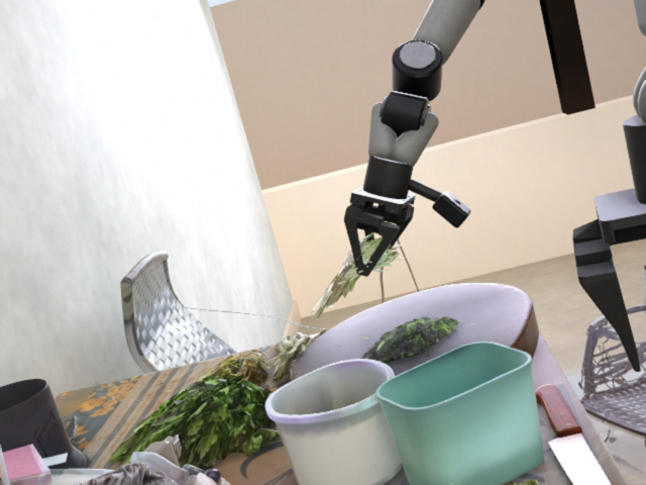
Query: I wonder if the knife seen at (566, 449) is further away from the camera than the woven chair seen at (622, 416).
Options: No | Yes
Result: No
Query: How far into the scene is the mint green plastic container seen at (456, 416), counting from the camera?
Options: 1252 mm | 864 mm
Result: 864 mm
Query: How far is the knife seen at (566, 449) located from the mint green plastic container seen at (456, 416)?
Options: 283 mm | 146 mm
Result: 146 mm
Query: Identify the one closer to the camera: the spot at (529, 414) or the spot at (404, 134).
Options: the spot at (404, 134) | the spot at (529, 414)
Result: the spot at (529, 414)
